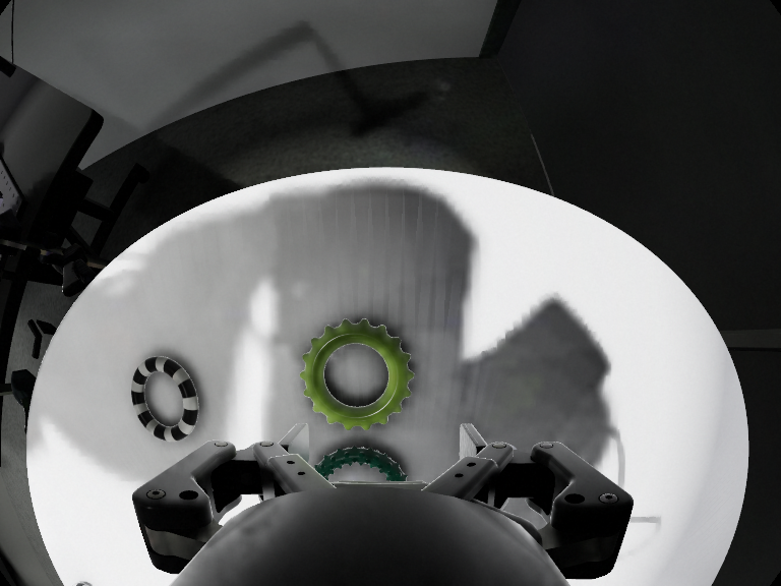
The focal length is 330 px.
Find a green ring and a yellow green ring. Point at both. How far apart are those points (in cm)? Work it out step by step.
Green ring: at (351, 458), depth ≈ 17.6 cm
Yellow green ring: at (400, 378), depth ≈ 17.8 cm
Gap across the image ≈ 5.7 cm
Depth gap = 17.8 - 17.6 = 0.2 cm
Straight-line distance = √(gap across the image² + depth gap²) = √(5.7² + 0.2²) = 5.7 cm
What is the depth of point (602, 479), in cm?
7.5
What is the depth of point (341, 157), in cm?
132.7
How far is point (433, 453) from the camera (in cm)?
18.6
